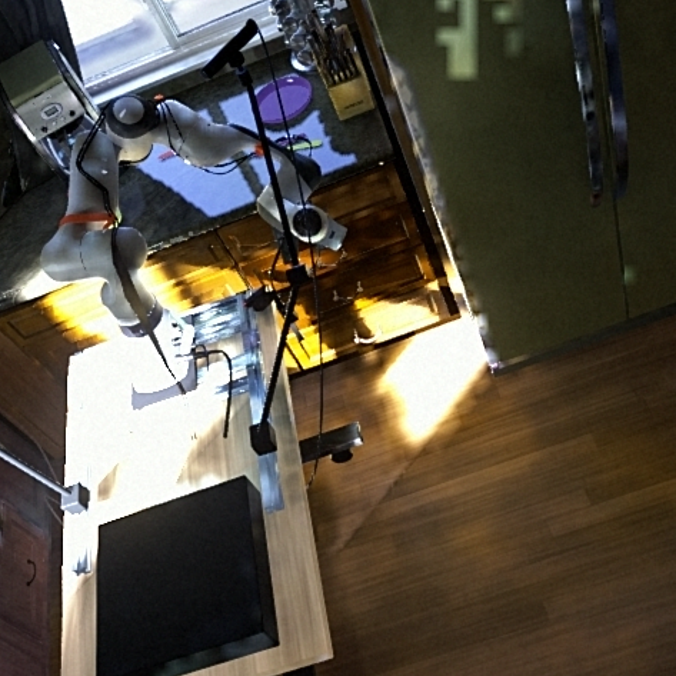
Question: How far is point [307, 252] from where the picture was taken? A rough figure will do.
Answer: Its depth is about 2.7 m.

Question: Given point [366, 187] and point [263, 628], return the one closer to the camera.
Answer: Point [263, 628].

Question: Depth estimate for point [327, 309], please. A rough figure will do.
Answer: Around 2.9 m.

Question: Compute the depth of point [117, 319] in camera coordinates. A rough figure will do.
Answer: Close to 2.2 m.

Question: Between point [366, 187] and point [307, 252], how far is it? A rough figure will do.
Answer: Best guess: 0.3 m.

Question: Would you say point [27, 342] sits under 4.1 m away from the camera?
Answer: yep

Question: Say the depth of point [27, 120]. A rough figure will do.
Answer: I'd estimate 2.5 m.

